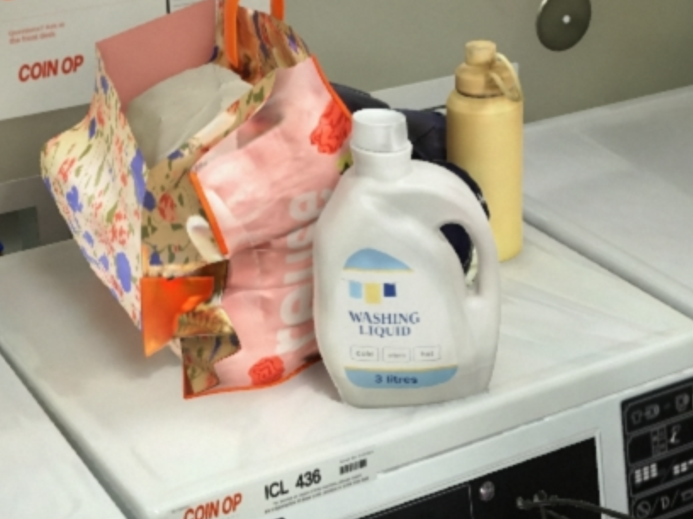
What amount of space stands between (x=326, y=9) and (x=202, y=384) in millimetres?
790

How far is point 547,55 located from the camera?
2523 mm

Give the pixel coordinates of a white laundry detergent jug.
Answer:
(391, 272)

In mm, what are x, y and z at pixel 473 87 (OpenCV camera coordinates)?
(146, -199, 1866)

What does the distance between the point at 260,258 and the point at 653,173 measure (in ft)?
2.420

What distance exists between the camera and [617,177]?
2187 mm

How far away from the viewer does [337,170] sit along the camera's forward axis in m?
1.618

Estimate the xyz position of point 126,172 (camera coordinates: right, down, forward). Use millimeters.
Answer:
(-232, -92, 1699)

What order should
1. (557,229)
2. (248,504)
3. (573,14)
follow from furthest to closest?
(573,14), (557,229), (248,504)

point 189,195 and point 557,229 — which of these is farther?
point 557,229

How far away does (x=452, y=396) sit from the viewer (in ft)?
5.381

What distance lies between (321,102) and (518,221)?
0.428 m

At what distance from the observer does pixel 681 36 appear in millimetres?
2646

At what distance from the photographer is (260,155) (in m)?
1.596

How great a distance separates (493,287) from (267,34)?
0.393 m

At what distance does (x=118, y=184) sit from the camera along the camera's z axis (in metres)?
1.727

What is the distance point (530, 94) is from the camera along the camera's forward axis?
2534 mm

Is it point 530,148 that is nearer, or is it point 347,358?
point 347,358
